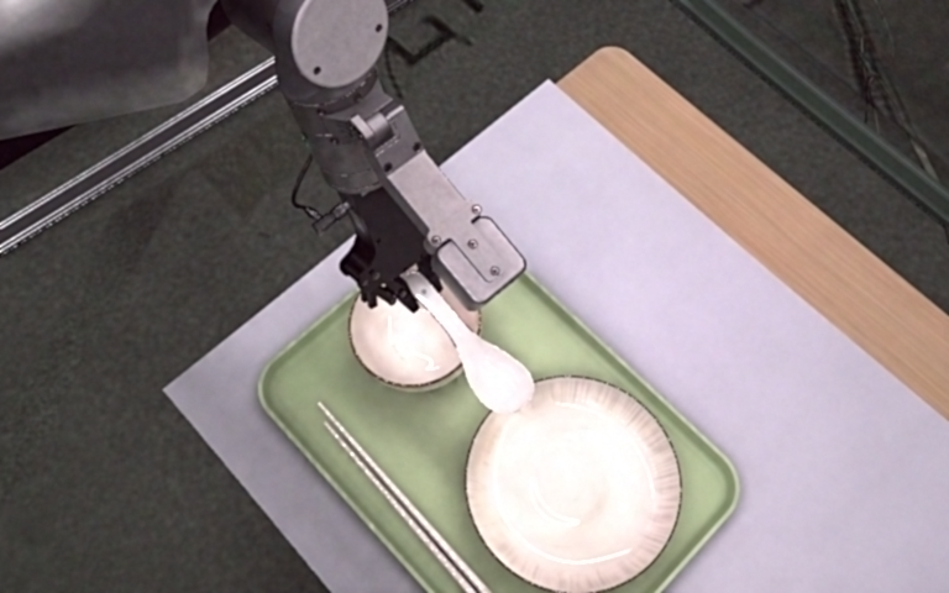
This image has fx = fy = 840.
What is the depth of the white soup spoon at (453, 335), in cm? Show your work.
True size ≈ 12.0 cm
Edge pixels: (414, 295), (524, 406)
Size in pixels = √((524 − 414)² + (406 − 295)²) = 156 px
Depth = focal length × true size / size in pixels = 840 × 12.0 / 156 = 64.6 cm
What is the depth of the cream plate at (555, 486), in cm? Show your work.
True size ≈ 18.1 cm
Edge pixels: (464, 484), (681, 484)
Size in pixels = 681 − 464 = 217 px
Depth = focal length × true size / size in pixels = 840 × 18.1 / 217 = 70.1 cm
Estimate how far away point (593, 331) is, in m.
0.789
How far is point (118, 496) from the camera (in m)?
1.341
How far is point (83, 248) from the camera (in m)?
1.509
